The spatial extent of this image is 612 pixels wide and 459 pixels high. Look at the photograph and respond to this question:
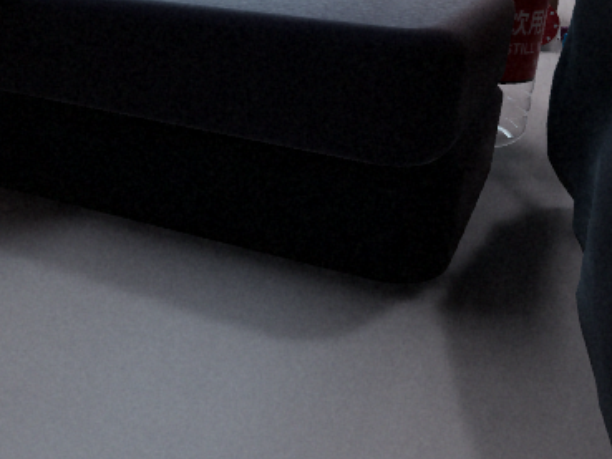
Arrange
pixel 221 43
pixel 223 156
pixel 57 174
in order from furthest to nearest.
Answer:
pixel 57 174 > pixel 223 156 > pixel 221 43

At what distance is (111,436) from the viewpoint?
174mm

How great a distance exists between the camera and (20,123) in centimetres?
28.1

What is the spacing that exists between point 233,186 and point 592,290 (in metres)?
0.12

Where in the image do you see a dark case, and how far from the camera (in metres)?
(299, 60), 0.221 metres

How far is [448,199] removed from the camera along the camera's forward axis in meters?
0.24

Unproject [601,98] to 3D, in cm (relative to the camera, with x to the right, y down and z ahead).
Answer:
(9.4, -4.2, 24.0)

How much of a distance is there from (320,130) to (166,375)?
0.09 metres

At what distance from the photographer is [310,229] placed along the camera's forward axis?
251mm

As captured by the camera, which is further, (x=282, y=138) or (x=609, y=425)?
(x=282, y=138)

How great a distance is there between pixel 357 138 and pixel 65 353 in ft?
0.35

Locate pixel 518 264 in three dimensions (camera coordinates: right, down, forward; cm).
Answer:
(7.6, 1.2, 27.5)

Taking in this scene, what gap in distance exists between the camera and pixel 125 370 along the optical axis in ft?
0.65

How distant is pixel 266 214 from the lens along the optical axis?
25.6 cm

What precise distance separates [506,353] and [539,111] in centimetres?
28.6

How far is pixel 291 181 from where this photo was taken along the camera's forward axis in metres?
0.25

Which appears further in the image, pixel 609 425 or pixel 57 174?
pixel 57 174

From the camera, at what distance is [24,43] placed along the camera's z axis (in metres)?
0.26
